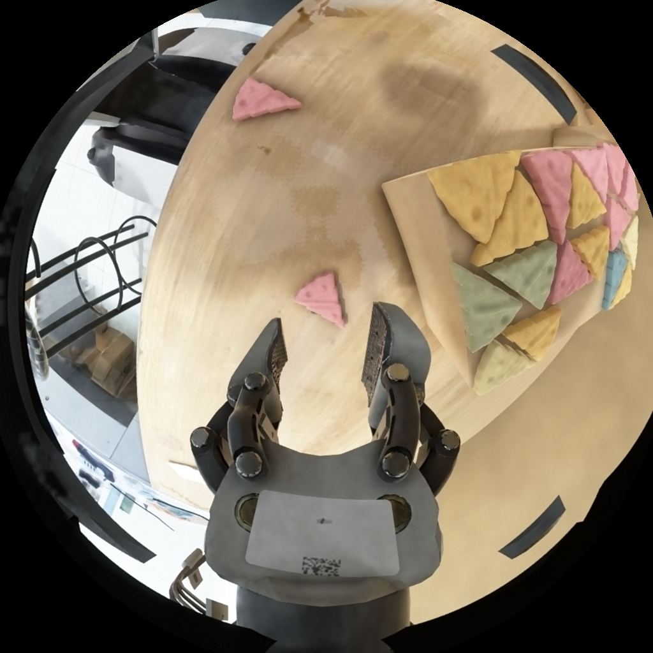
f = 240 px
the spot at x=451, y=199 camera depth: 71 mm
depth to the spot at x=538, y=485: 169 mm
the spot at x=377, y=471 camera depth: 60 mm
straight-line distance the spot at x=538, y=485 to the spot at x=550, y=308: 269 mm
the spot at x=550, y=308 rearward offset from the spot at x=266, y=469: 40 mm
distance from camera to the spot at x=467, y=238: 85 mm
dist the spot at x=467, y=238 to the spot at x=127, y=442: 1048 mm
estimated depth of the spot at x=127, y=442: 584 mm
